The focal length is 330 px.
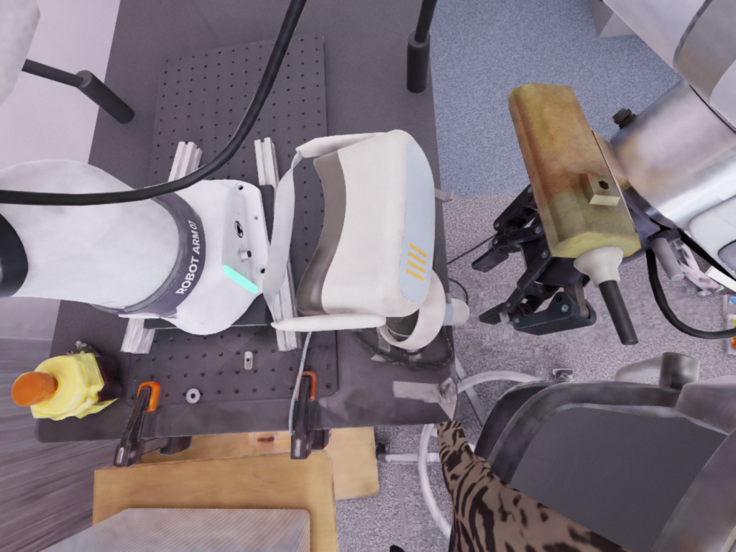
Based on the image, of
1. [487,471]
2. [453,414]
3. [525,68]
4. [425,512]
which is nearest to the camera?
[487,471]

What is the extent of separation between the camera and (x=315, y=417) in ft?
1.450

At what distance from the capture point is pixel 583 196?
168 millimetres

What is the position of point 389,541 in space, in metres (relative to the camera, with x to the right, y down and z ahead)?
(0.074, 0.897, 1.110)

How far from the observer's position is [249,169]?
0.529 m

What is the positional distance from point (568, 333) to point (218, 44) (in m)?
1.347

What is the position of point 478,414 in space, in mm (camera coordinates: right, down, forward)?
(348, 436, 1037)

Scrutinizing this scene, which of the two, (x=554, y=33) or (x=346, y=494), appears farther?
(x=554, y=33)

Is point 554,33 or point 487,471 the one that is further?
point 554,33

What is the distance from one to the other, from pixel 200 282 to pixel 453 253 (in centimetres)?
111.0

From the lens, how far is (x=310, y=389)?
431 millimetres

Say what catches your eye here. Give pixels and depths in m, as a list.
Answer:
- emergency stop button (66,387): 0.416 m
- headset (376,264): 0.248 m
- clamp (126,449): 0.416 m

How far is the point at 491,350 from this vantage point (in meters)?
1.224

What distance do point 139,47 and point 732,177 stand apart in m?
0.873

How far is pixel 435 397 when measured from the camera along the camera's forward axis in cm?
43.1

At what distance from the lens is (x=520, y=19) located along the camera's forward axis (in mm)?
1561

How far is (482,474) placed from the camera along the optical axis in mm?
210

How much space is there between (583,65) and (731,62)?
1827mm
